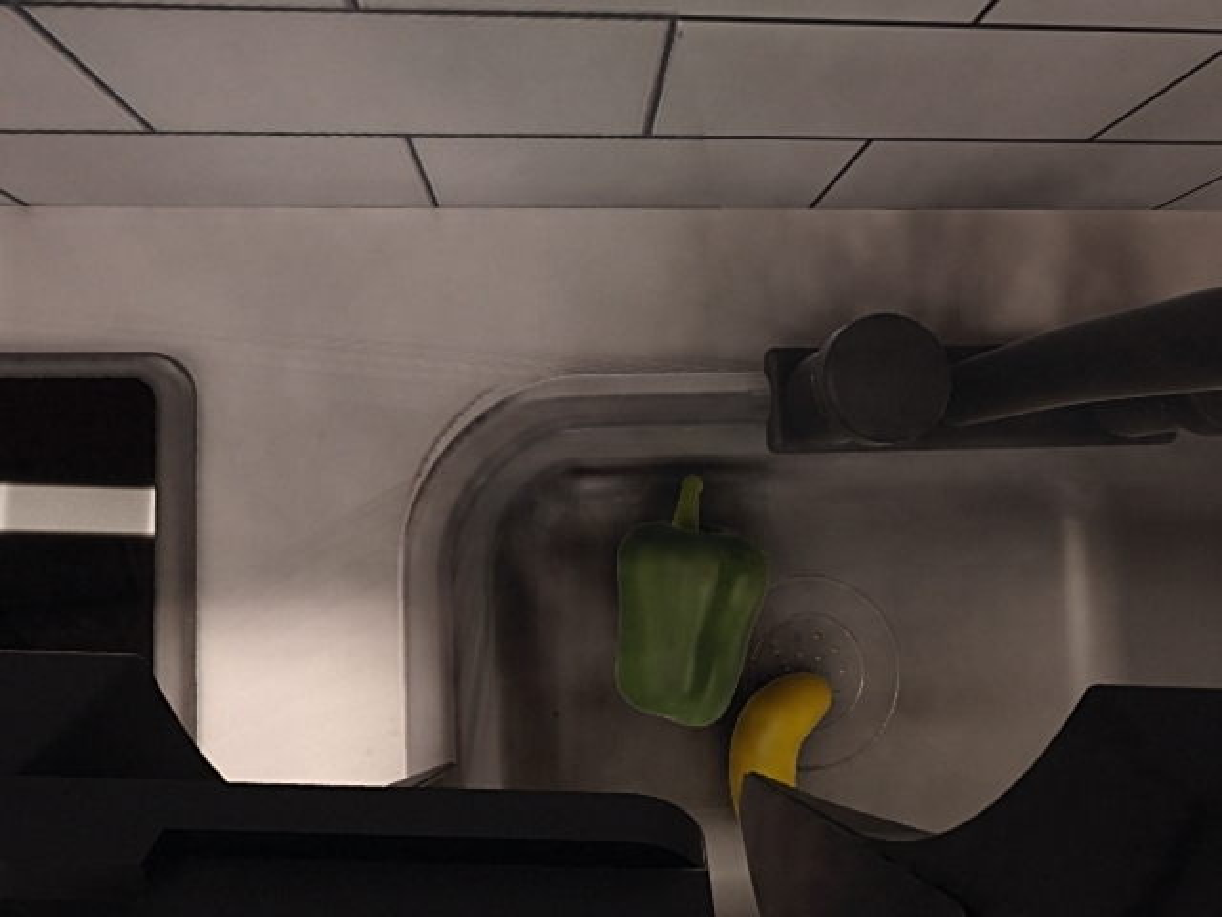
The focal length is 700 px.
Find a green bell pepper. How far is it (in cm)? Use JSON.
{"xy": [663, 665], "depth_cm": 19.7}
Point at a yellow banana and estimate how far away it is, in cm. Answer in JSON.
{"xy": [768, 740], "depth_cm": 21.7}
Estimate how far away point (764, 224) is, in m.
0.19
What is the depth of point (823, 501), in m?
0.24
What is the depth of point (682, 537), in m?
0.20
